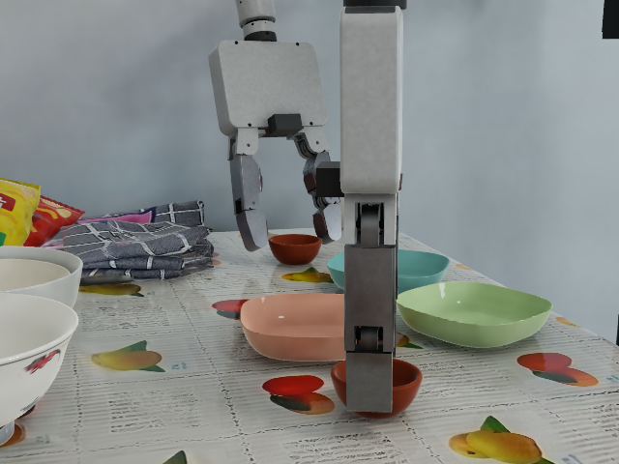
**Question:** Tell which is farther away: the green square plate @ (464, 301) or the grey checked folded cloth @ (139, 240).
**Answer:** the grey checked folded cloth

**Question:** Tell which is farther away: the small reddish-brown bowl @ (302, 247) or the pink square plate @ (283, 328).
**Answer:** the small reddish-brown bowl

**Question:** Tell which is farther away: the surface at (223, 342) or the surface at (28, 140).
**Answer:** the surface at (28, 140)

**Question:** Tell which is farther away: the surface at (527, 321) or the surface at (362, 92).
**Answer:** the surface at (527, 321)

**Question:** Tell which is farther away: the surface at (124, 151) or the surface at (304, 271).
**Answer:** the surface at (124, 151)

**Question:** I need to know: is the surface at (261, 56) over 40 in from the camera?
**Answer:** yes

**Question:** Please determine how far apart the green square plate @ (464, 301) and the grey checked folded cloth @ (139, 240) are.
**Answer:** about 17.1 in

